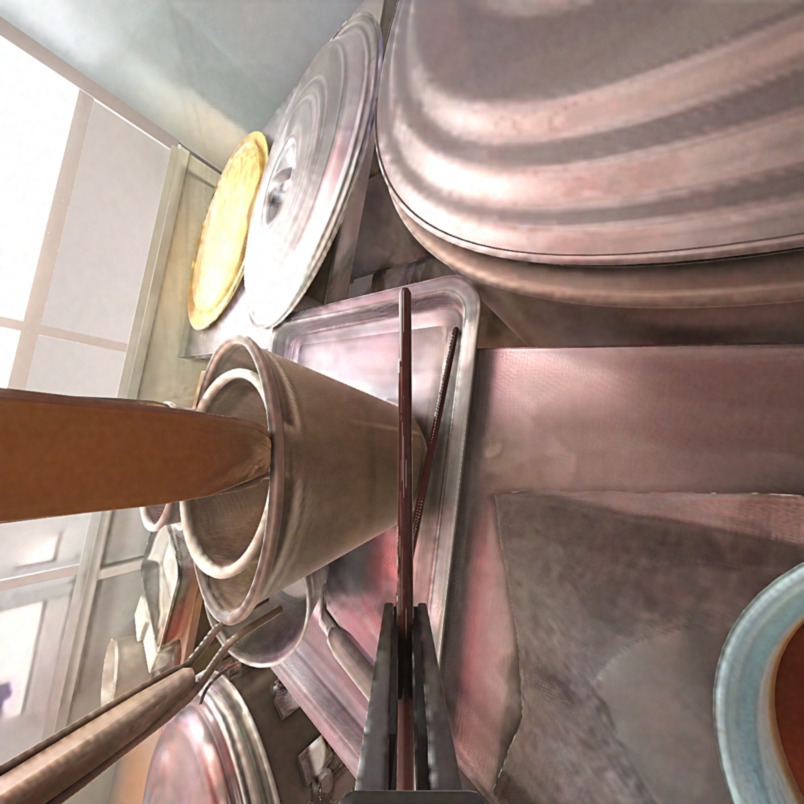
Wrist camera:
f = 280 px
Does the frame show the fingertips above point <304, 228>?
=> no
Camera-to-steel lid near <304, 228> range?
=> about 31.8cm
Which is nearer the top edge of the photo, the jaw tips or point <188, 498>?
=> point <188, 498>
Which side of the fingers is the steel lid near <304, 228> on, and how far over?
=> 11.3cm left
